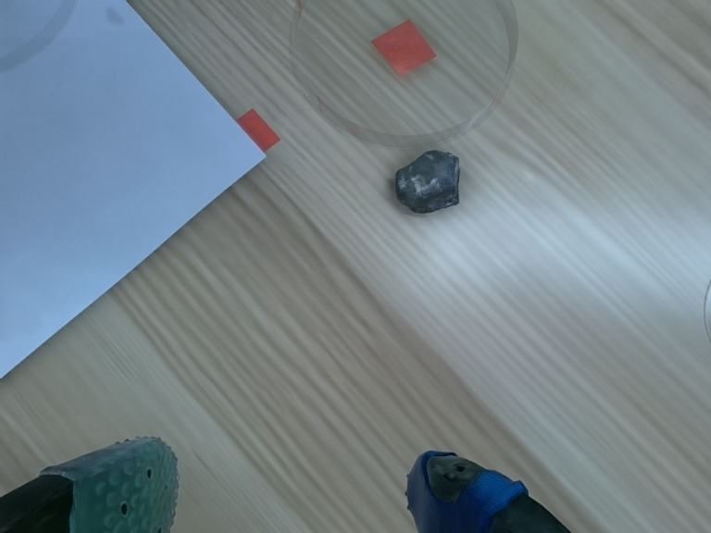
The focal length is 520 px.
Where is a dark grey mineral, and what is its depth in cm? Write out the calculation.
Position in the image: (419, 192)
Opposite edges: (427, 151), (427, 212)
Apparent size = 212 - 151 = 61 px
Physical size ≈ 2.5 cm
Distance from the camera = focal length × physical size / apparent size = 520 × 2.5 / 61 = 21.3 cm
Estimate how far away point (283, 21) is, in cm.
23.3
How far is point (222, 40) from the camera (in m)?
0.23
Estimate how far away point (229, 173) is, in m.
0.22
